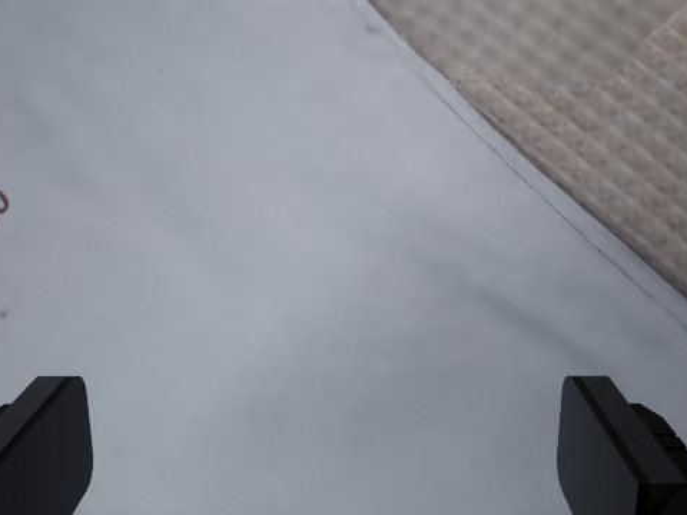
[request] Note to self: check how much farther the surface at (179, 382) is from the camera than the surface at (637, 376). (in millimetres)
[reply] Approximately 51 millimeters.
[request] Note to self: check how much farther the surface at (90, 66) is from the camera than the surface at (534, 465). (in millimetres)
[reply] Approximately 71 millimeters.
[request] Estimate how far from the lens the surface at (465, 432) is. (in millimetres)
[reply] Approximately 276 millimeters.
